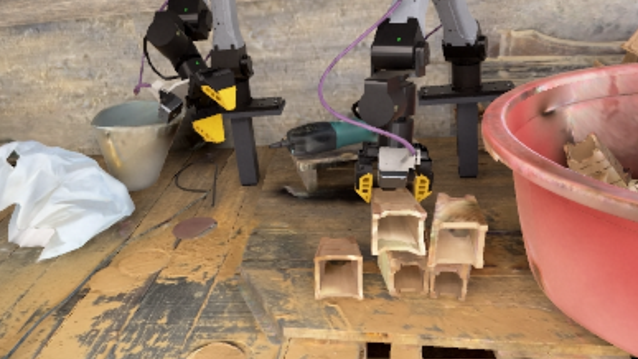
### Next, the distance between the white plastic bag @ (46, 198) and point (140, 219). Reply in plain English.
Around 21.2 centimeters.

### How distant is point (342, 284) from point (261, 338)? Reply in plain English.
It's about 17.0 centimeters.

### Figure out whether the white plastic bag @ (46, 198) or point (142, 4) is nearer the camera. Reply in plain English.
Closer: the white plastic bag @ (46, 198)

### Estimate the distance from the camera to point (399, 18). Reply in plain English.
103.8 centimeters.

### Is point (442, 221) less than 50 centimeters out from the lens? (Y/N)
N

